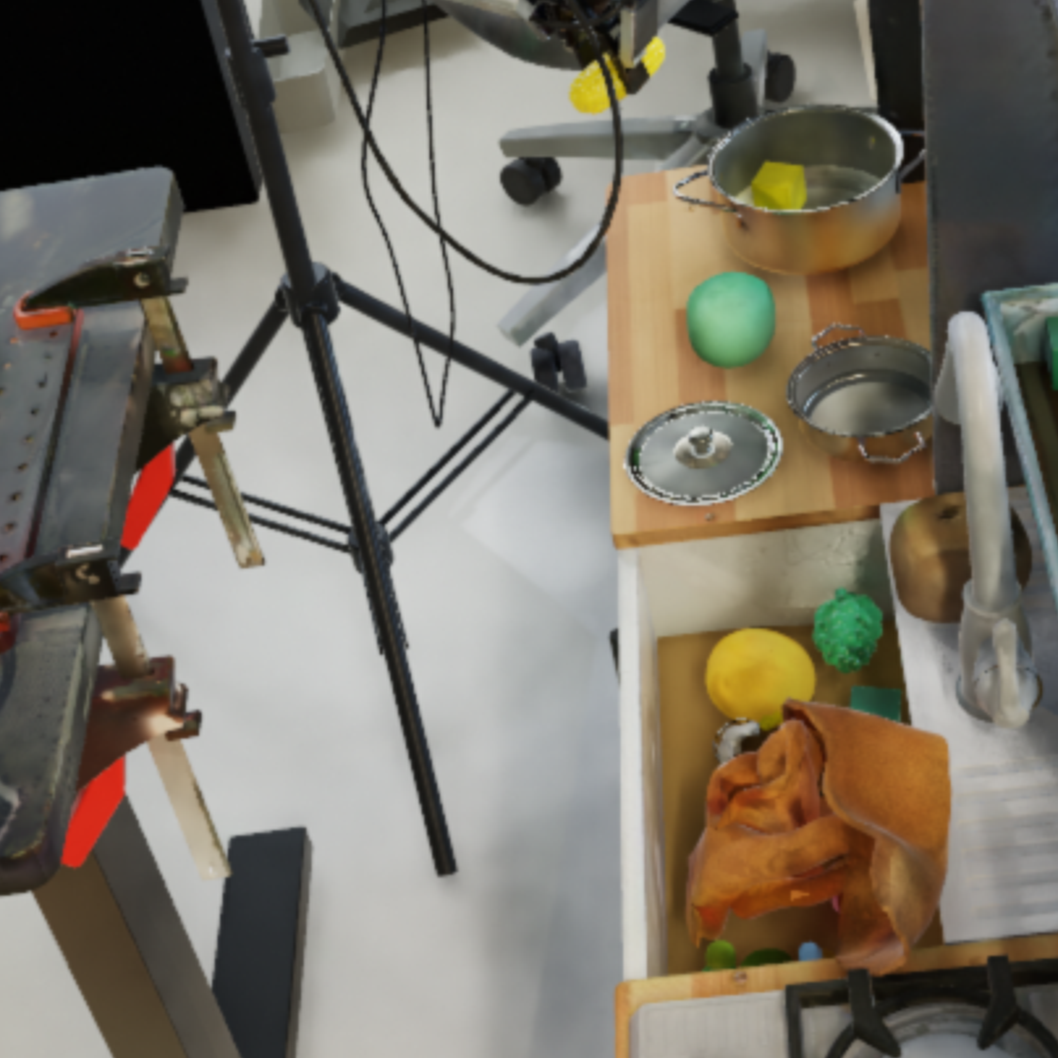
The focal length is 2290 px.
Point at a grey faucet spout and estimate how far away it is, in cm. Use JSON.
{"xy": [991, 580], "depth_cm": 118.3}
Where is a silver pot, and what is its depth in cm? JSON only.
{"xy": [868, 195], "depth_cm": 154.1}
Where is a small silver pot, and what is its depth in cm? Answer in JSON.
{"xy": [849, 381], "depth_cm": 148.0}
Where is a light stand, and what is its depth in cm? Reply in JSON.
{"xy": [320, 297], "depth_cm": 195.8}
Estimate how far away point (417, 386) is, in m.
2.505
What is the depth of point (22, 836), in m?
1.095
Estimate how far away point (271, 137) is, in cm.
187.7
